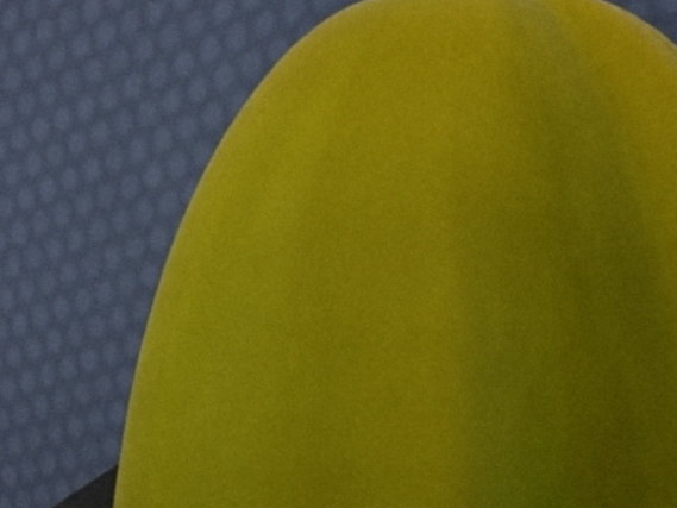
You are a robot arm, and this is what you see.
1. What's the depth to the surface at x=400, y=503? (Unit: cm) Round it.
Roughly 7cm from the viewpoint.
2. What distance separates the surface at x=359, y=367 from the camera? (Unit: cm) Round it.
Looks like 7cm.
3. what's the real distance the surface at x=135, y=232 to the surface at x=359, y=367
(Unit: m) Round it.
My estimate is 0.12m.
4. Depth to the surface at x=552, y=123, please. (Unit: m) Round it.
The surface at x=552, y=123 sits about 0.08m away.
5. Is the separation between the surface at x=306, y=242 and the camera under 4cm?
no
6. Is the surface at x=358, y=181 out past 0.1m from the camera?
no
